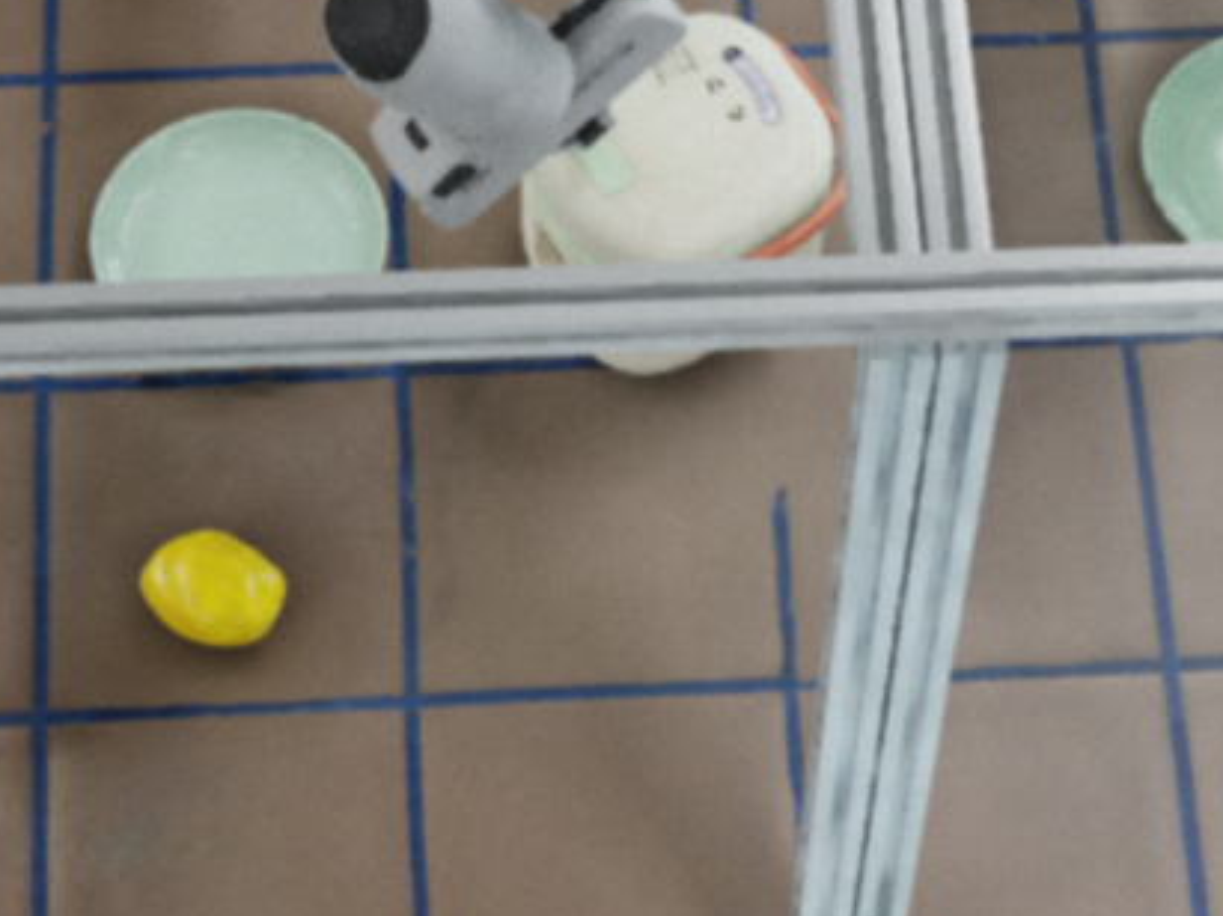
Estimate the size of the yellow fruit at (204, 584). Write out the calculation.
Physical size ~ 8.9 cm
Edge pixels: (154, 554), (270, 624)
Size in the image = sqrt((270 - 154)**2 + (624 - 554)**2) = 135 px
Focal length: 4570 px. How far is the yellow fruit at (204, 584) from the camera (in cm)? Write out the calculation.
Depth = focal length * physical size / size in the image = 4570 * 8.9 / 135 = 301.3 cm
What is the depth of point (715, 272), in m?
2.014
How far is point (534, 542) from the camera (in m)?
2.981
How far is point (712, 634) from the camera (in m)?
2.950
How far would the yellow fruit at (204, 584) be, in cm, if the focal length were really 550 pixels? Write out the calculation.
Depth = focal length * physical size / size in the image = 550 * 8.9 / 135 = 36.3 cm
